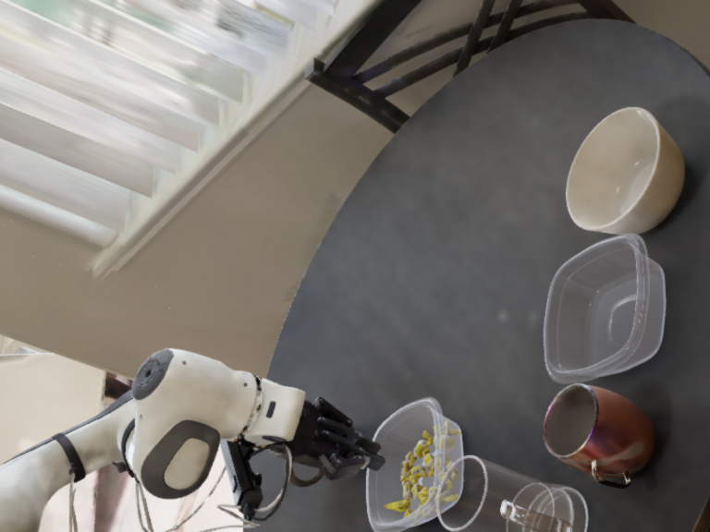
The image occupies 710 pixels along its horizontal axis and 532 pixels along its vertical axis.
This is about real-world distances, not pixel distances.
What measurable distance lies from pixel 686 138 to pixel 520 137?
34.8 centimetres

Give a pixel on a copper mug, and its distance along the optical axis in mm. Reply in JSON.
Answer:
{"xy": [605, 449], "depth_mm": 1647}

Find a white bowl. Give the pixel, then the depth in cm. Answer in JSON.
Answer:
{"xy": [628, 160], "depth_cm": 188.4}

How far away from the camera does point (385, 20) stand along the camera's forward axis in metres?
2.413

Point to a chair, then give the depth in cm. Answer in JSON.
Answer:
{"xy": [318, 73], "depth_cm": 244.1}

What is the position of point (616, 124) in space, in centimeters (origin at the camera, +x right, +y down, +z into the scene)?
(32.4, -17.6, 185.4)

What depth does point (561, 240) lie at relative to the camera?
6.482 feet

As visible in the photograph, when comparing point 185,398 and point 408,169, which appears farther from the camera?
point 408,169

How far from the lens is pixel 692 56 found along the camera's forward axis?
1889 millimetres

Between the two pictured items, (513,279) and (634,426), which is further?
(513,279)

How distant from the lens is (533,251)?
79.43 inches

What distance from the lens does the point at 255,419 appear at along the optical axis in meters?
1.858

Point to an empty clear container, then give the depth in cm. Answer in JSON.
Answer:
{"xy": [582, 316], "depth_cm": 186.4}

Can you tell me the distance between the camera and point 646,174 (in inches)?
73.44

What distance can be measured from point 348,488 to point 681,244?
0.665 meters

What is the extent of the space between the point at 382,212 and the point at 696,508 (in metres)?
0.911

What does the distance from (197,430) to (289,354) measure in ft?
2.148

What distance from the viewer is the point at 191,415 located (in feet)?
5.981

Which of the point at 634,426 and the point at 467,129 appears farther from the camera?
the point at 467,129

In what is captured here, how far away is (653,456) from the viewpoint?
5.550 ft

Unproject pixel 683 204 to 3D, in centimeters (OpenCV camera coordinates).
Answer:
(39.6, -7.4, 180.2)
